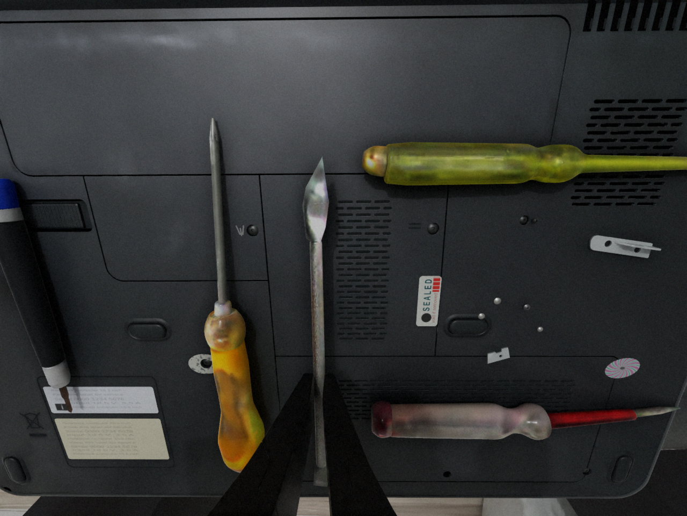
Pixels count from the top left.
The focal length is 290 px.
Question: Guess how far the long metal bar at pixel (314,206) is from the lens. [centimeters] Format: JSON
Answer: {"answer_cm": 10.4}

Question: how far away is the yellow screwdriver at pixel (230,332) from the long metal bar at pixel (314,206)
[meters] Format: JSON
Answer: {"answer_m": 0.064}

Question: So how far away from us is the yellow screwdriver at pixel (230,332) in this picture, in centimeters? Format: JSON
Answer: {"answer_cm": 12.0}

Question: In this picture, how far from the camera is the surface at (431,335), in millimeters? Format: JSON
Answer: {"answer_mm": 136}

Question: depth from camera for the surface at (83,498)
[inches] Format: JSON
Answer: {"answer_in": 12.2}

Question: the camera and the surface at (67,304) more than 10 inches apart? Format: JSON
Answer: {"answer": false}

